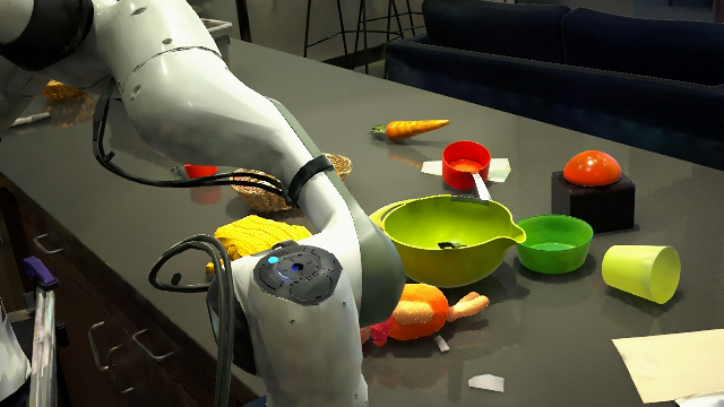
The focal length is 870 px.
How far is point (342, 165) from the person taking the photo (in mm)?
1624

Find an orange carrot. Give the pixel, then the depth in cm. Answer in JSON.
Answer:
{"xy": [403, 127], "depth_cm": 181.3}

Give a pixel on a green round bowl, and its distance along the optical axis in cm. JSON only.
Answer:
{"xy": [565, 244], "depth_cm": 134.1}

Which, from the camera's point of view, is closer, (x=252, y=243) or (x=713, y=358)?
(x=713, y=358)

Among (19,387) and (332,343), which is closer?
(332,343)

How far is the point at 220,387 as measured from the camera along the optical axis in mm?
613

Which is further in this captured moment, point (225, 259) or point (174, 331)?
point (174, 331)

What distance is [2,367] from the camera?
119.4 centimetres

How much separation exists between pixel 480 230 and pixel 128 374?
74.0cm

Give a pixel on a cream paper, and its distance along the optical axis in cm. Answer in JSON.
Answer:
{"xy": [691, 371], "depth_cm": 102.9}

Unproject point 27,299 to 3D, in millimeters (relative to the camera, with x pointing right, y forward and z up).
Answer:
(-611, 1595, -175)

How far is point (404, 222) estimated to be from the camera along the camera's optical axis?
4.383ft

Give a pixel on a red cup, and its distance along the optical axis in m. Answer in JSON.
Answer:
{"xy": [458, 172], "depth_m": 1.551}

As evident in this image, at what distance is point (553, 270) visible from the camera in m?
1.26

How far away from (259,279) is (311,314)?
0.05m

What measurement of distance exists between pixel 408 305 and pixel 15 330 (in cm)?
69.5

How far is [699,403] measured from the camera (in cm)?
96.9

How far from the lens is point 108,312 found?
63.43 inches

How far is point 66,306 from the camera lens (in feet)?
6.19

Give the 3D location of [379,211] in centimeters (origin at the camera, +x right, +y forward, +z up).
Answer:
(2.7, 132.2, -1.3)

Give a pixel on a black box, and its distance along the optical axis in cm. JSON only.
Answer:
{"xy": [587, 197], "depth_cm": 134.6}

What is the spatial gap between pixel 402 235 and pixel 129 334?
547 millimetres
